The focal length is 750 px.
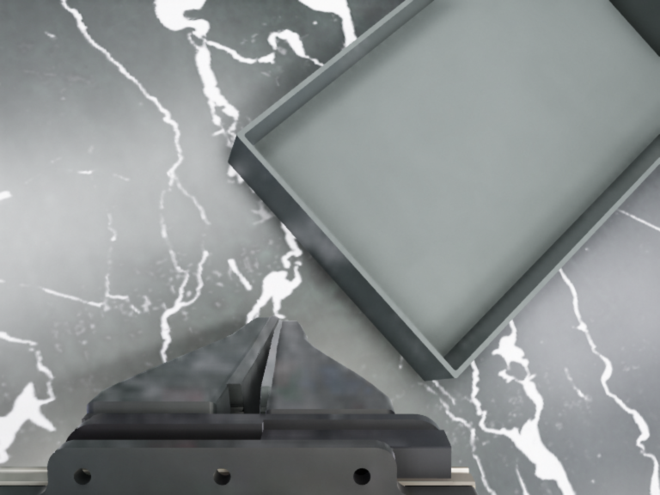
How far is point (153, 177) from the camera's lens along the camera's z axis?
235 mm

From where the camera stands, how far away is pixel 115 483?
107mm

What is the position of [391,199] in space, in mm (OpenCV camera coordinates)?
(21, -16, 250)

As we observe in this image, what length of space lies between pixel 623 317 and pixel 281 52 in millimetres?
151

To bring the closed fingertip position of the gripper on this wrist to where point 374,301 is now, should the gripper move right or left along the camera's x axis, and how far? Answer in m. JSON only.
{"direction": "right", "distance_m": 0.029}

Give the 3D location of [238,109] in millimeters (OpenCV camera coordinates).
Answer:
(-30, -45, 246)

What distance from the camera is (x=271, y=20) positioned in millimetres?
256

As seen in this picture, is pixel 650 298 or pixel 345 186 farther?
pixel 650 298

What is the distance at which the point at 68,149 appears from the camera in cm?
23.0

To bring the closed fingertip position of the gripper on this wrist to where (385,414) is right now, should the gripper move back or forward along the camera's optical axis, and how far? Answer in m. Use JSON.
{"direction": "back", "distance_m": 0.079}

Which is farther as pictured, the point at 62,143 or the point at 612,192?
the point at 612,192

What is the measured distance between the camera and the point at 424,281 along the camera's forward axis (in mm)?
247

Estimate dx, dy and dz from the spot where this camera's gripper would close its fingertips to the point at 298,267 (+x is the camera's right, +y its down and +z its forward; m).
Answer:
(0.005, -0.029, 0.038)

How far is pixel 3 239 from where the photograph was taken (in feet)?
0.724

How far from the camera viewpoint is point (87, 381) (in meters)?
0.218

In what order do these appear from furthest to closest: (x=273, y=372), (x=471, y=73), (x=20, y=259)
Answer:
1. (x=471, y=73)
2. (x=20, y=259)
3. (x=273, y=372)

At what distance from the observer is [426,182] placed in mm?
254

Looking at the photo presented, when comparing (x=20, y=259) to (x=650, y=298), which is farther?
(x=650, y=298)

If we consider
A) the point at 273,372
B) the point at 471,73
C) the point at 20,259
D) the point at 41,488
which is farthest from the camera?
the point at 471,73

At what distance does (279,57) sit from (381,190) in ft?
0.188

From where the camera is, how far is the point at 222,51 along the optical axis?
0.249 metres

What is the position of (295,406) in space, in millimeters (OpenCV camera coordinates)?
(-6, 26, 125)

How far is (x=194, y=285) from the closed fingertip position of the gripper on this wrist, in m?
0.046

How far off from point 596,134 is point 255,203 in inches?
5.10

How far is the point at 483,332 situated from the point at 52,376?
0.423ft

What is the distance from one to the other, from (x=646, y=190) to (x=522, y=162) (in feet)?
0.169

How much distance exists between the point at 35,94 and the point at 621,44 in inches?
8.35
